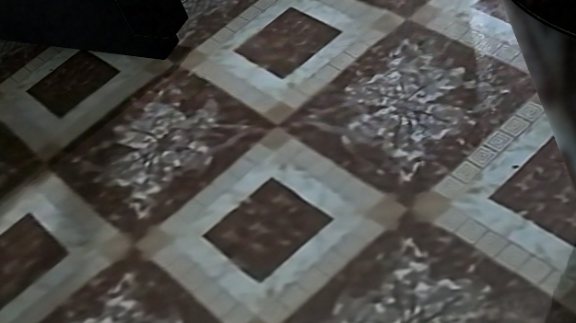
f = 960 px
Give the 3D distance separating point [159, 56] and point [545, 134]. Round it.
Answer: 47cm
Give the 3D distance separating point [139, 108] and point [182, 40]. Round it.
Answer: 12cm
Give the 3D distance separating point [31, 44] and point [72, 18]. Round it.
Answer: 11cm
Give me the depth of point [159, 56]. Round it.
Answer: 114cm
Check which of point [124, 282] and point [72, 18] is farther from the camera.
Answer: Point [72, 18]
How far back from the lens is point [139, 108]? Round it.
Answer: 110cm
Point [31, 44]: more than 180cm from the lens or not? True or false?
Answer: False
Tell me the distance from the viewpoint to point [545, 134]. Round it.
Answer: 89cm
